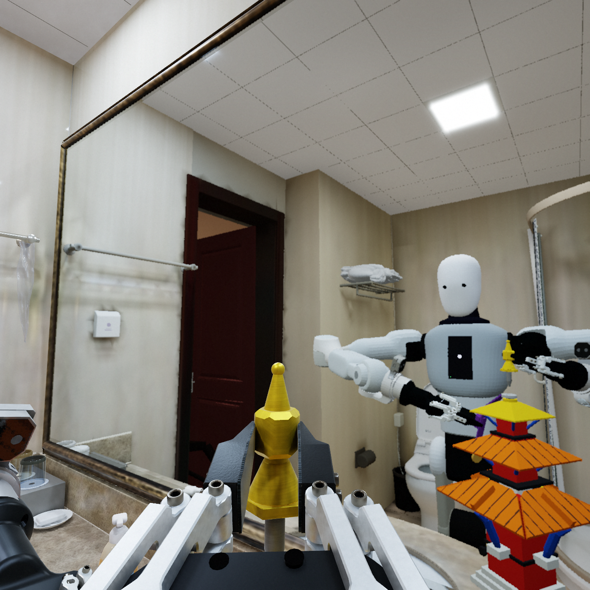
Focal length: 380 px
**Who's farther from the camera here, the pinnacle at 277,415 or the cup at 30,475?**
The cup.

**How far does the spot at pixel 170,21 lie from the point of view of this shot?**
43.3 inches.

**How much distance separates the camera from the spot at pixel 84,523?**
43.0 inches.

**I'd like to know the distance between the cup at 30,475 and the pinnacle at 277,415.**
52.6 inches.

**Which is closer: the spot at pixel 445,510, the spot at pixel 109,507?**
The spot at pixel 445,510.

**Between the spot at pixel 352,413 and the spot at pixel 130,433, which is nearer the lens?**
The spot at pixel 352,413.

